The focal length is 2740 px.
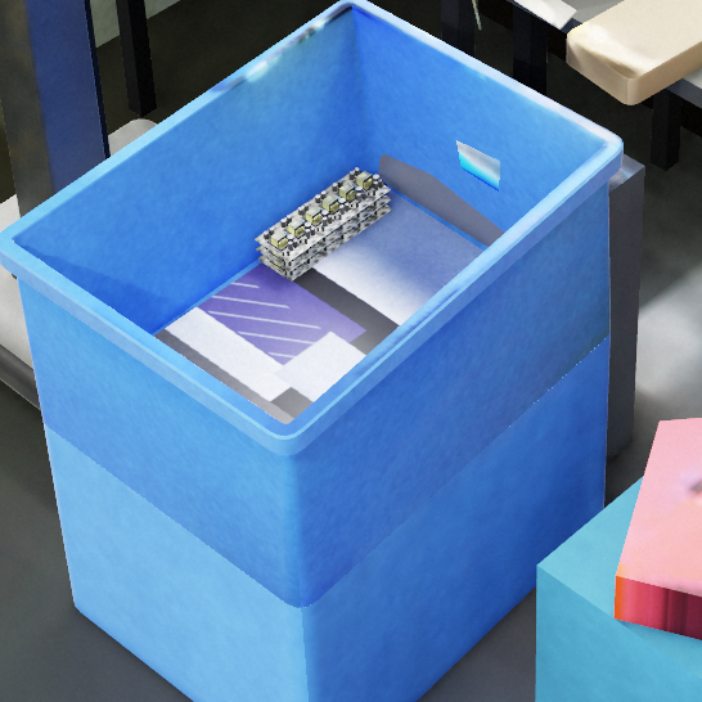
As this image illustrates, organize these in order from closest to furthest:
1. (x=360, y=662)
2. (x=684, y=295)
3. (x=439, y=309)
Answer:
(x=439, y=309)
(x=360, y=662)
(x=684, y=295)

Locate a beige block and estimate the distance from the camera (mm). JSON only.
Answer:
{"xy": [689, 35], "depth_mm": 3494}

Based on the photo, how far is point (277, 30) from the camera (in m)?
4.831

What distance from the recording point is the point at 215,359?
12.147 ft

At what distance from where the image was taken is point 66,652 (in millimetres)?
3855

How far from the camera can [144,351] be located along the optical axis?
327.0 cm

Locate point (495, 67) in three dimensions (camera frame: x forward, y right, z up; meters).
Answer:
(4.733, 0.250, 0.491)

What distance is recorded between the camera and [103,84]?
4.744m

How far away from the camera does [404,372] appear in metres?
3.319

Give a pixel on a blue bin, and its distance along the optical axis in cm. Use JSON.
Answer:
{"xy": [288, 532], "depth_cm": 329.9}

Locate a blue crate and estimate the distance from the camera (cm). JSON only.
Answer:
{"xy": [196, 628], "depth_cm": 364.5}

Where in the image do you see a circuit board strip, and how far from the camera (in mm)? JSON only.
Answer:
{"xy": [333, 206], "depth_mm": 3830}

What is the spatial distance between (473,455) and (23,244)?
643mm

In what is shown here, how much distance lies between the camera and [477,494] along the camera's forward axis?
3625mm

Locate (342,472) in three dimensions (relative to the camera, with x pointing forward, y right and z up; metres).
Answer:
(3.310, -0.010, -0.147)

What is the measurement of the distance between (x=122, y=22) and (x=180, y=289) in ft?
3.074

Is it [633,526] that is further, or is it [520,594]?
[520,594]

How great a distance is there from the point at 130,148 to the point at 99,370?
305 mm

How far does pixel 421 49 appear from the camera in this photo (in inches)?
144.04

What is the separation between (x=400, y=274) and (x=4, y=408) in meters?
0.743

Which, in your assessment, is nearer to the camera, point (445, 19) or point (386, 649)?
point (386, 649)
